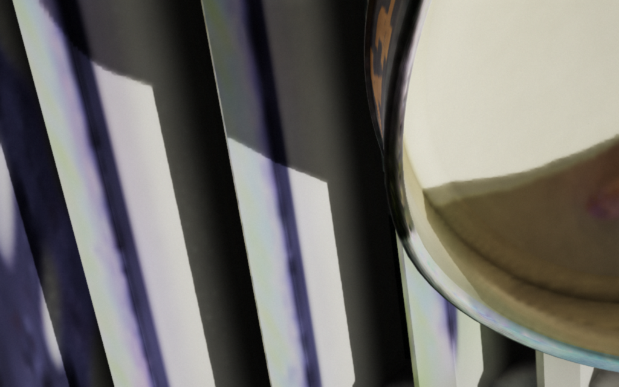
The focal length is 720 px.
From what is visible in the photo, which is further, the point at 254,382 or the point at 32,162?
the point at 254,382

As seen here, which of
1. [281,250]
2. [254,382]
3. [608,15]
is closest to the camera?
[608,15]

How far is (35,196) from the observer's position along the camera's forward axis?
0.654 ft

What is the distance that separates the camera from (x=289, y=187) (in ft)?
0.622

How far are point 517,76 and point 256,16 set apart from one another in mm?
64

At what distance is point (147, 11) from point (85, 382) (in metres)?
0.111

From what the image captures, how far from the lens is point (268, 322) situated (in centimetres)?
19.7

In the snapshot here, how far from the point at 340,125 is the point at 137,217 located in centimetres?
6.2

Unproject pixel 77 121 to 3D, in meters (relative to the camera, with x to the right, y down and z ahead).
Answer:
(-0.057, -0.018, 0.177)

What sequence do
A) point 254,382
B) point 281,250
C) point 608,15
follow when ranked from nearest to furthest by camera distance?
point 608,15 → point 281,250 → point 254,382

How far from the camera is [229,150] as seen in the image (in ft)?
0.602

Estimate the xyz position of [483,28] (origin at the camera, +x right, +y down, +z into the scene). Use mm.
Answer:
(40, -38, 164)

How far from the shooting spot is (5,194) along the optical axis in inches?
7.57

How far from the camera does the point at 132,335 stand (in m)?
0.194

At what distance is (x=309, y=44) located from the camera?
0.191 metres

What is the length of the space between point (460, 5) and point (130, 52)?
0.084 m

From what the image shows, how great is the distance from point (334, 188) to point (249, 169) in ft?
0.100

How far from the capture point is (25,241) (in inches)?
7.79

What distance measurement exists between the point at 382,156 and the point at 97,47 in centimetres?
11.0

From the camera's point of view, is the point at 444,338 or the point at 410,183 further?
the point at 444,338

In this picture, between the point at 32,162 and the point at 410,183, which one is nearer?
the point at 410,183

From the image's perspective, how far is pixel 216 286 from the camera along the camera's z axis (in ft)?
0.703

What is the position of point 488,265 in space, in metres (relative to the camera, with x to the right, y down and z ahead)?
(0.045, 0.018, 0.182)
